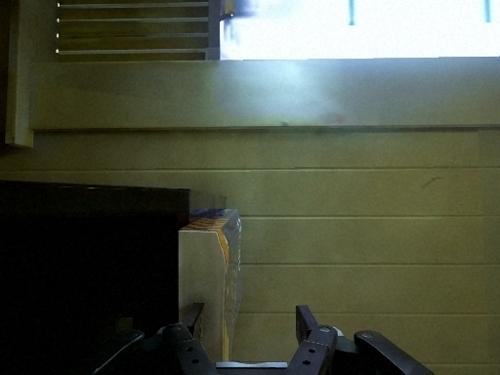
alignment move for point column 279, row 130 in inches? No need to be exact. 2 right and 8 up
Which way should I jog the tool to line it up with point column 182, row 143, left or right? left
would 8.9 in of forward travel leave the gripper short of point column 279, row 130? Yep
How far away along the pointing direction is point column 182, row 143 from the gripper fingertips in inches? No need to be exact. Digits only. 13
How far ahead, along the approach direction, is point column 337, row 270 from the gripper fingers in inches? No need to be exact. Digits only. 12
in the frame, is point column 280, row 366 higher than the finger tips Nope
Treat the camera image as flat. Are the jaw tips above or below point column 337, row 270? Below
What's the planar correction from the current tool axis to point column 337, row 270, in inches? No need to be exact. 6 right and 2 down
